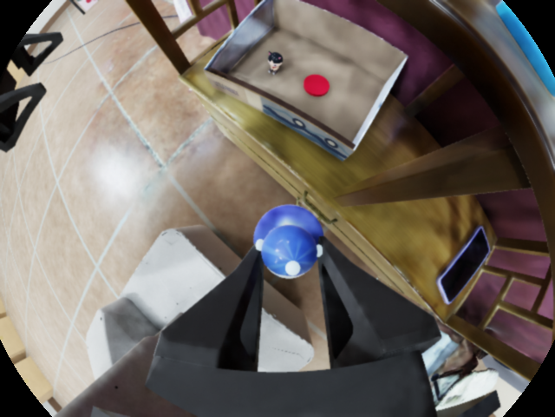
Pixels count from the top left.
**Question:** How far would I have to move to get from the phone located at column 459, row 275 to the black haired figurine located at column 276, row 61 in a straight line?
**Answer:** ~52.8 centimetres

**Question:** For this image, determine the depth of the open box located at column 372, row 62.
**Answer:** ~29.1 centimetres

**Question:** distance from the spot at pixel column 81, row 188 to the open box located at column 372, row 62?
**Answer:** ~121.5 centimetres

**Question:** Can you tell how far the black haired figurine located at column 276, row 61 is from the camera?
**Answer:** ~28.9 centimetres

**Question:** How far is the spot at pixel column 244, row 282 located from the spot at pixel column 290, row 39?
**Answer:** ~44.3 centimetres

